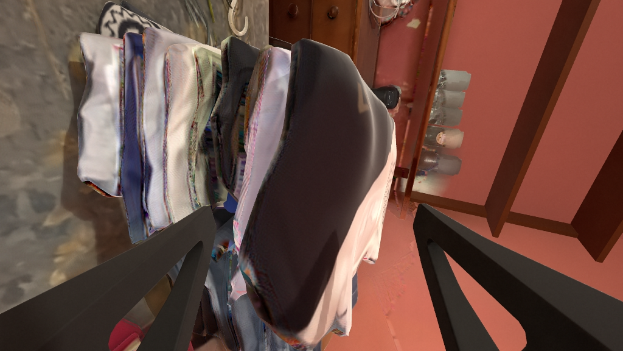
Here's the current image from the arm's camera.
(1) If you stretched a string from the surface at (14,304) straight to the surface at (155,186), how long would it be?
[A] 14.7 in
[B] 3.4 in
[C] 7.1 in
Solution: C
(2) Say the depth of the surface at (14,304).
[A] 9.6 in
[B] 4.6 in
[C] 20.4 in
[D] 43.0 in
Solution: A
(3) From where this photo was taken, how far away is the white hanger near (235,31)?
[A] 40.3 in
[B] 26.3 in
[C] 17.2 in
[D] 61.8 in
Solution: C
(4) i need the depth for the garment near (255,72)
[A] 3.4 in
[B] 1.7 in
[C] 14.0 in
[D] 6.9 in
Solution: D
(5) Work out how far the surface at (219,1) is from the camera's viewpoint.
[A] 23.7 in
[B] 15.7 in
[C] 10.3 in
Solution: B
